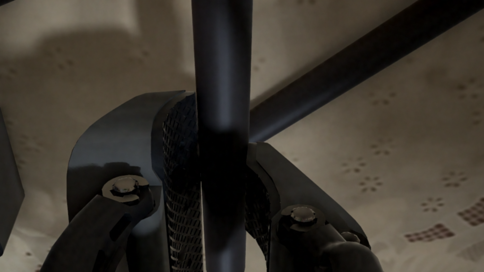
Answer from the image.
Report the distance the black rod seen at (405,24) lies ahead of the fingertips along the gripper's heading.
3.6 cm.
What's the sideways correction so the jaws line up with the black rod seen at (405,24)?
Probably 5.9 cm right.
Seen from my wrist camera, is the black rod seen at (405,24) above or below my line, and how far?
You need 2.9 cm up.
